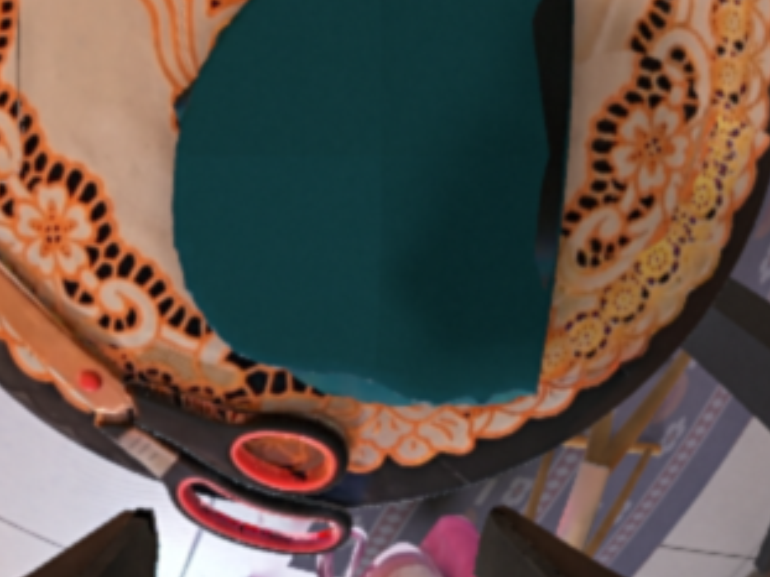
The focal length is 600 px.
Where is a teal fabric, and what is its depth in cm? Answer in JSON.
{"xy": [372, 105], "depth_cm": 19.5}
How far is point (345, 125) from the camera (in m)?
0.197
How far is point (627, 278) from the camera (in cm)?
23.0
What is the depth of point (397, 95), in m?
0.194
